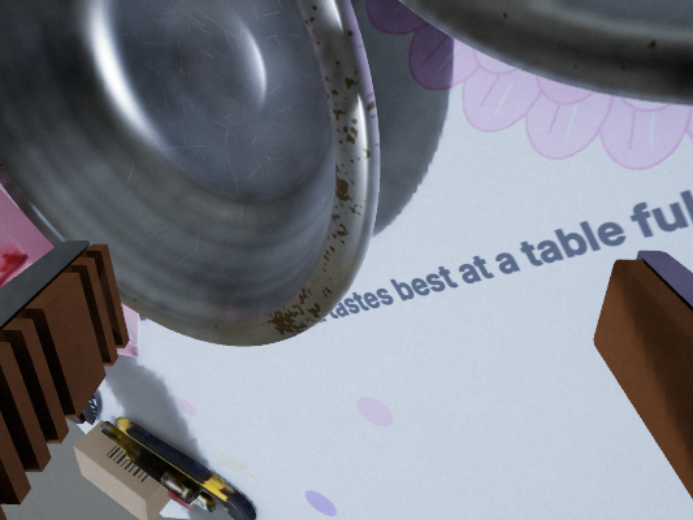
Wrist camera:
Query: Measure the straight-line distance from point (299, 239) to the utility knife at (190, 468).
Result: 30.7 centimetres
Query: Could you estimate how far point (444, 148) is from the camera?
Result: 17.0 centimetres
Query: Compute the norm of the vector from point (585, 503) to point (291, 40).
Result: 22.4 centimetres
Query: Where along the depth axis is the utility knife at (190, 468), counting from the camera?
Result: 42.0 centimetres
